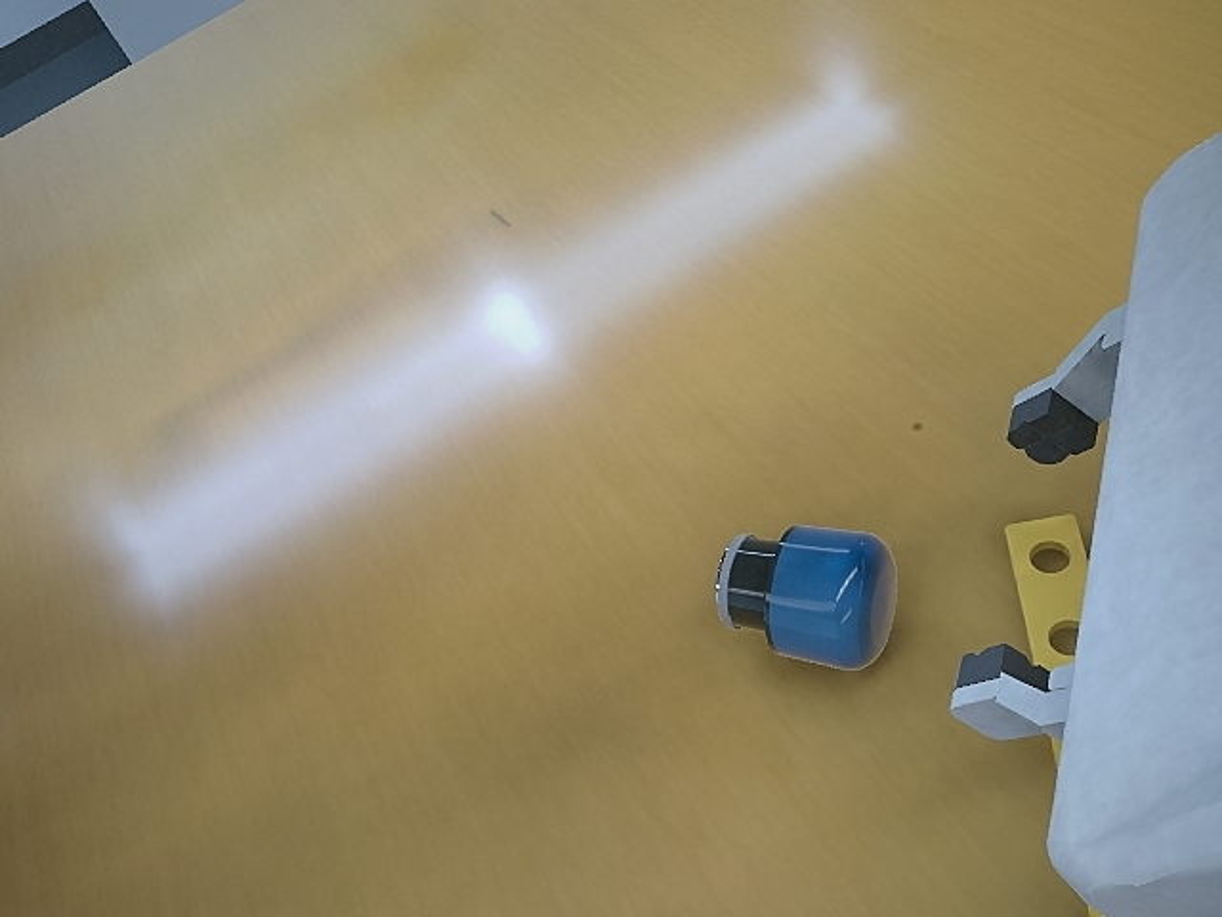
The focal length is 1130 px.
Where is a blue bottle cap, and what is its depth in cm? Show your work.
Pixel: (831, 595)
Endpoints: (716, 585), (895, 605)
Apparent size = sqrt((895 - 716)^2 + (605 - 585)^2) = 180 px
Physical size: about 5.6 cm
Distance from the camera = focal length * physical size / apparent size = 1130 * 5.6 / 180 = 35.2 cm
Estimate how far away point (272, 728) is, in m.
0.428
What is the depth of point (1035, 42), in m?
0.543
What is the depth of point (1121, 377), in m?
0.269
